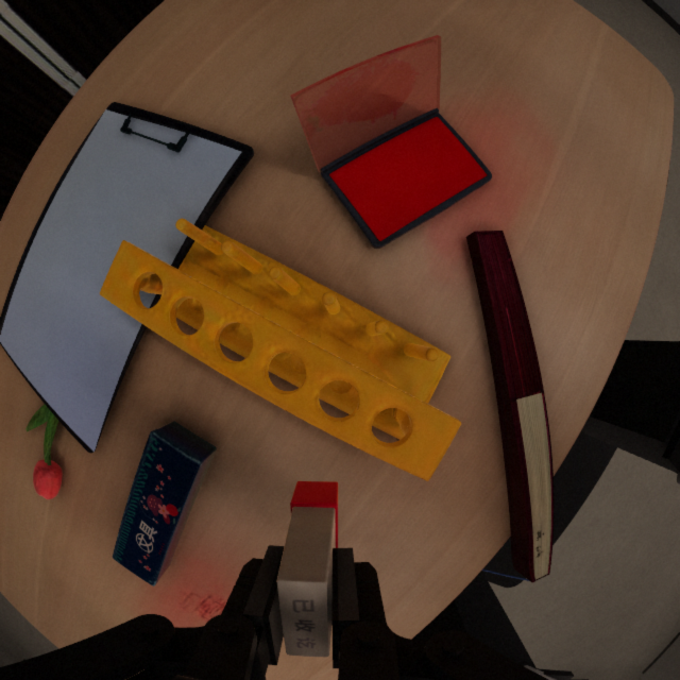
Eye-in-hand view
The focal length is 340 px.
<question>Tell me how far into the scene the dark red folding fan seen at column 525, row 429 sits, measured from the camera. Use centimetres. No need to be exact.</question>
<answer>That's 24 centimetres.</answer>
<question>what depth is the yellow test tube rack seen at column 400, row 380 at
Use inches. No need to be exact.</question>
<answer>The depth is 10 inches.</answer>
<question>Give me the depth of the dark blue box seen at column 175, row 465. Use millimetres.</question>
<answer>227 millimetres.</answer>
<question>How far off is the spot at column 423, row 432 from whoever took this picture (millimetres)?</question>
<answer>Estimated at 173 millimetres.</answer>
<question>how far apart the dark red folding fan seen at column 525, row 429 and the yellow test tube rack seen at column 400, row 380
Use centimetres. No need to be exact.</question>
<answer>11 centimetres</answer>
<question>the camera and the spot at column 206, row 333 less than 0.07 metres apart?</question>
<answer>no</answer>
